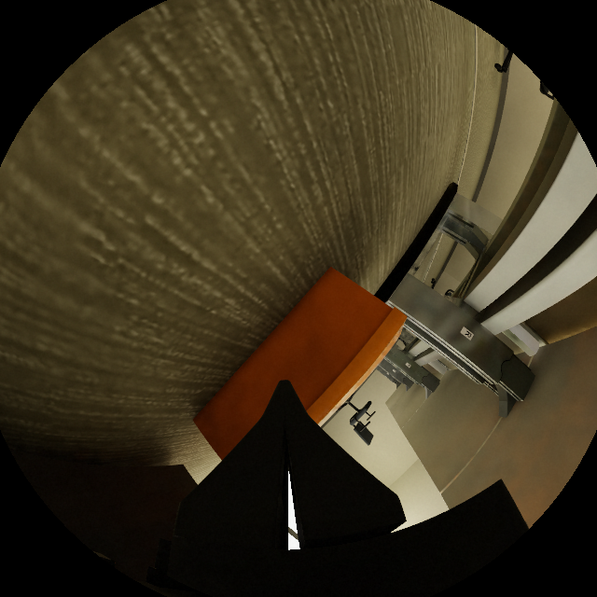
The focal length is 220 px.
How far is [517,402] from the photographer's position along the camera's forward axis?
0.479 meters

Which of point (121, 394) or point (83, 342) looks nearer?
point (83, 342)

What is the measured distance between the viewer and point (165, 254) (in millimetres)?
168

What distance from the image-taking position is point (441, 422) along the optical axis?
103.7 centimetres

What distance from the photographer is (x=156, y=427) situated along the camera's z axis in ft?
0.932

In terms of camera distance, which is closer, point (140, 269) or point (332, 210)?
point (140, 269)

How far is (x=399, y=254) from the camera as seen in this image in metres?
0.741

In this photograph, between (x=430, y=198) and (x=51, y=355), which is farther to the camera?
(x=430, y=198)

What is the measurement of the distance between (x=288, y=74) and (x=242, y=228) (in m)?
0.163

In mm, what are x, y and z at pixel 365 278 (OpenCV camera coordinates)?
(182, -55, 593)

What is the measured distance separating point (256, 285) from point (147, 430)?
30.9 centimetres

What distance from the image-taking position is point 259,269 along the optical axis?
271 millimetres

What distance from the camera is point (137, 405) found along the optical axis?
0.228 metres

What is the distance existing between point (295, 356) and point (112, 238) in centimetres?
30.2

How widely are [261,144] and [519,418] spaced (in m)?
0.980

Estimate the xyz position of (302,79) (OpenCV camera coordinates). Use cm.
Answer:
(0.4, -20.9, 14.2)

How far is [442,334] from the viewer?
64.7cm
